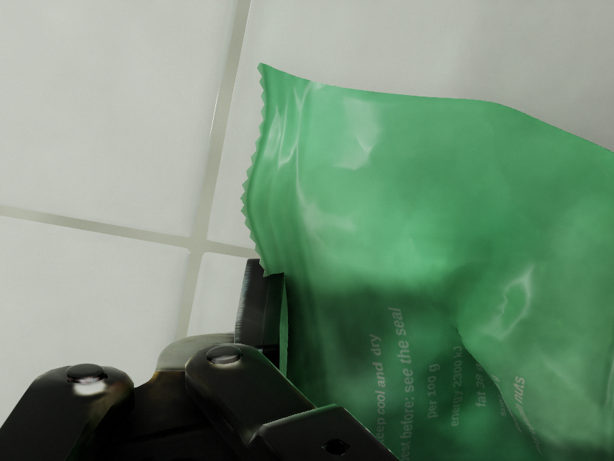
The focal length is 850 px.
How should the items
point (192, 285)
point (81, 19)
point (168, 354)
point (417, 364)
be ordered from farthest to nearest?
point (192, 285) > point (81, 19) > point (417, 364) > point (168, 354)

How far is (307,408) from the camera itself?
10.8cm

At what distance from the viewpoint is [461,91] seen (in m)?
0.220

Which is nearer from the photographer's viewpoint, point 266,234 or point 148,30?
point 266,234

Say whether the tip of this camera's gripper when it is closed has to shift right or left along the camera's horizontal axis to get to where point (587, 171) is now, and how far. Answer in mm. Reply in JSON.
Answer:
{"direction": "right", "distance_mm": 21}

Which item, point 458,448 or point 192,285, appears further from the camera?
point 192,285

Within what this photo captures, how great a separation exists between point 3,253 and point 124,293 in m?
0.034

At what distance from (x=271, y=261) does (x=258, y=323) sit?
20mm

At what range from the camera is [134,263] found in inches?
9.16

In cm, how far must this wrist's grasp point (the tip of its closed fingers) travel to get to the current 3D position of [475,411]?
2.5

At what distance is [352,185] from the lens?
0.481 ft

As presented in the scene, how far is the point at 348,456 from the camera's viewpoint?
92mm

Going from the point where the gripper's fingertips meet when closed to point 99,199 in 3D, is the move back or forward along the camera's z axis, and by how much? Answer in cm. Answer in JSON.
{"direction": "forward", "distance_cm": 5.3}

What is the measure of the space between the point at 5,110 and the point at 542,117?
0.139 meters

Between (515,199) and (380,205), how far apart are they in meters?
0.023

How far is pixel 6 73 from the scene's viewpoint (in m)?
0.212

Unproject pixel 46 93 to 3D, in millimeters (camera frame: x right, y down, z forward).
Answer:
(-65, -34, 214)

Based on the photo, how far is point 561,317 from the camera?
0.478ft

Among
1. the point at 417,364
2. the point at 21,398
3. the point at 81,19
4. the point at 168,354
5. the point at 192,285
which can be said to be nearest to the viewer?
the point at 21,398

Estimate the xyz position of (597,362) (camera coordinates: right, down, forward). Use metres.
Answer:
(0.050, 0.023, 0.144)

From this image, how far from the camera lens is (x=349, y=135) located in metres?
0.145

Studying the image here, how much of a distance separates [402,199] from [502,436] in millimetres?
54

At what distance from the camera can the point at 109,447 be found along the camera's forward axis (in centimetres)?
11.1

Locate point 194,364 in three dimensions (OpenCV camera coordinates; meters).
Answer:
(-0.016, 0.019, 0.118)

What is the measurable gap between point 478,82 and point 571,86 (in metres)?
0.025

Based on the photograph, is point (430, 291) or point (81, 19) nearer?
point (430, 291)

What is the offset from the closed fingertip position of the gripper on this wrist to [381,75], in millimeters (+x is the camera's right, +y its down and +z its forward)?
(-8, -52, 45)
